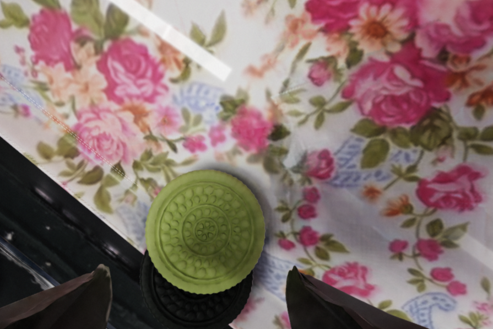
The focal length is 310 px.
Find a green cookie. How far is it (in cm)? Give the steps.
Location: (223, 236)
Edges: (205, 169), (205, 294)
Size in the image = 294 - 169 = 125 px
True size ≈ 4.5 cm
Depth = focal length * true size / size in the image = 310 * 4.5 / 125 = 11.2 cm
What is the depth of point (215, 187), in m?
0.121
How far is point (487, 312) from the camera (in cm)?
11.7
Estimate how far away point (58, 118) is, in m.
0.148
